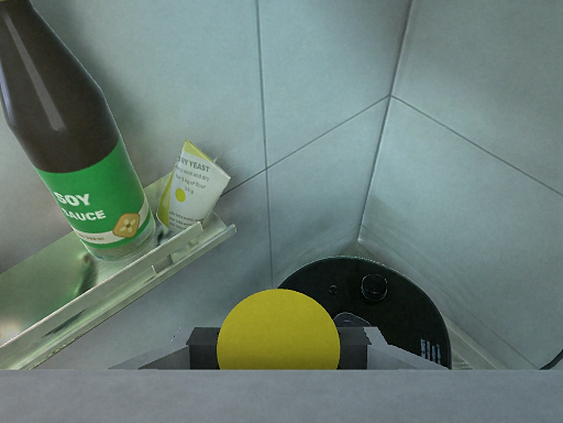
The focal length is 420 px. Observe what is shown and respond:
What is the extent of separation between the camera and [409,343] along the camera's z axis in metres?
0.53

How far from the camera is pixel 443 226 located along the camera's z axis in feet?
2.12

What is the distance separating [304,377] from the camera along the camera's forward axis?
0.284 feet

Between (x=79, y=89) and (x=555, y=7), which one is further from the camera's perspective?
(x=555, y=7)

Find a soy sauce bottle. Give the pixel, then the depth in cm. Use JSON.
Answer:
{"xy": [63, 102], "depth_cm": 22.6}

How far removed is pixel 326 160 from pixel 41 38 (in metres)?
0.42

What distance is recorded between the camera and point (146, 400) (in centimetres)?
7.9

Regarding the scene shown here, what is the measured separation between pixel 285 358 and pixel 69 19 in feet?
0.84

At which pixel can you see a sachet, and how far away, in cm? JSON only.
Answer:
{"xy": [185, 184], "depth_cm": 32.9}

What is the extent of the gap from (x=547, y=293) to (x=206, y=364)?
57.9cm

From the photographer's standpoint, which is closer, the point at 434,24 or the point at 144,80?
the point at 144,80

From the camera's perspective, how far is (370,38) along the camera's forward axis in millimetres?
481

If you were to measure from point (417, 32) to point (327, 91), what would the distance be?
0.14 metres

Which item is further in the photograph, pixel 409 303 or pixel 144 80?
pixel 409 303

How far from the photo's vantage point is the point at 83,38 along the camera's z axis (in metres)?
0.28

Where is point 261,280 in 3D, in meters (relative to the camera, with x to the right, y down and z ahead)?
(-0.033, 0.112, 0.681)

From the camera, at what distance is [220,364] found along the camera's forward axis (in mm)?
122

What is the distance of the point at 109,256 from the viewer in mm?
323

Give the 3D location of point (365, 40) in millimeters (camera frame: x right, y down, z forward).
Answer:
(96, -196, 478)
